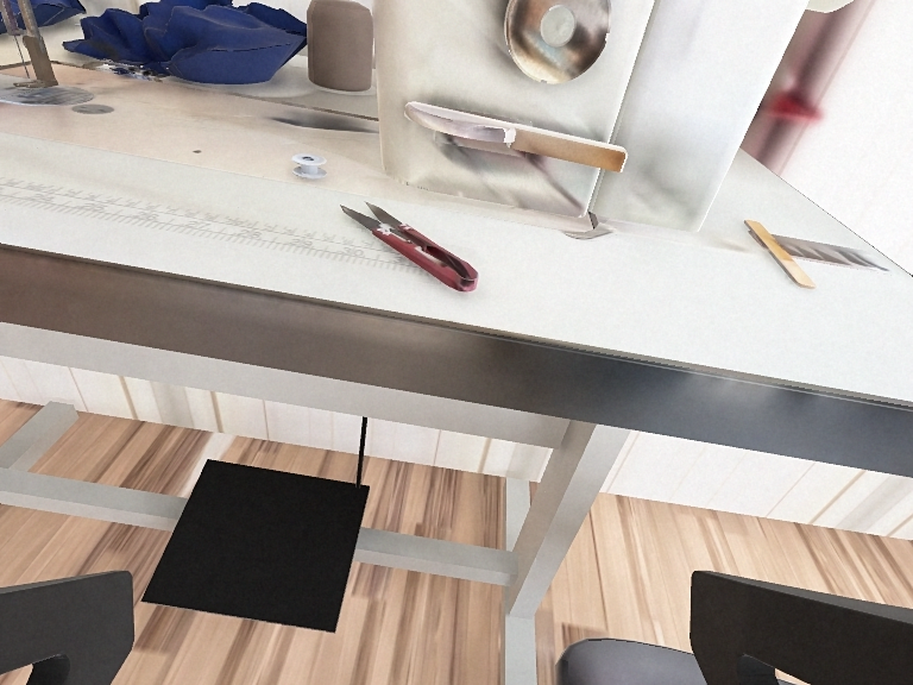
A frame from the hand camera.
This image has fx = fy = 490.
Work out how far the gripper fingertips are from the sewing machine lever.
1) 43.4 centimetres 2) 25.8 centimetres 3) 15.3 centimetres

2

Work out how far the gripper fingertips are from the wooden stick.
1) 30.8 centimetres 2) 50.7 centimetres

1

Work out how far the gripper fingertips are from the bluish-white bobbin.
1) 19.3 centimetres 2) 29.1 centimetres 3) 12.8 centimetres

2

